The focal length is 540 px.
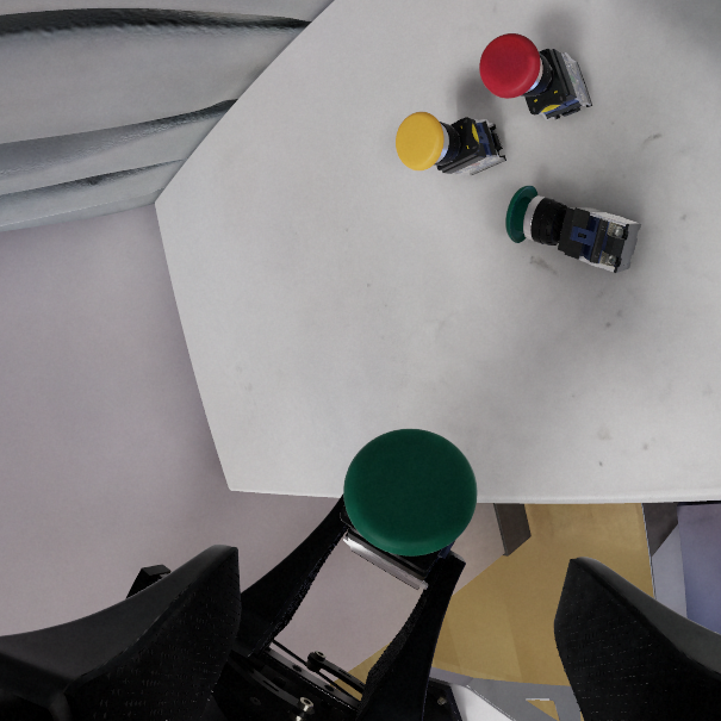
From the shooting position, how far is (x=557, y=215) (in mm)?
298

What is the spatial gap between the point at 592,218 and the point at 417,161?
111 mm

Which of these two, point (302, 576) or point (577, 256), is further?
point (577, 256)

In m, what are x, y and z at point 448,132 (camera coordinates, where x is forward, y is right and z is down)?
(0.311, 0.054, -0.143)

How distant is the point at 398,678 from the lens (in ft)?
0.532

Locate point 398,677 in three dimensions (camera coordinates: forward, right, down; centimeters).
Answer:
(16.2, 1.2, 11.0)

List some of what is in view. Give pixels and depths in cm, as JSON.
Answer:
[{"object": "green button", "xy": [401, 504], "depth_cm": 14.4}, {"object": "red button", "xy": [504, 58], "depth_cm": 25.0}]

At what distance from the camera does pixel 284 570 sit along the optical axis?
18.1 centimetres

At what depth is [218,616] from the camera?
3.99 inches

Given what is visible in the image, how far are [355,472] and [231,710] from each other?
0.336ft

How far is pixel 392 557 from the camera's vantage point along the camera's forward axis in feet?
0.580

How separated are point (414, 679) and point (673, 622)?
11.6 centimetres

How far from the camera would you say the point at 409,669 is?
0.164 metres

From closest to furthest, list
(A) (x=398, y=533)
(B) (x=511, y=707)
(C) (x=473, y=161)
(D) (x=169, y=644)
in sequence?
(D) (x=169, y=644) < (A) (x=398, y=533) < (C) (x=473, y=161) < (B) (x=511, y=707)

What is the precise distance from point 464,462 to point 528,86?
8.24 inches

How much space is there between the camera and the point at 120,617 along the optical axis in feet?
0.243

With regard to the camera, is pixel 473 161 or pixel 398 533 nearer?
pixel 398 533

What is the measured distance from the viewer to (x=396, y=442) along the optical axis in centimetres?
15.4
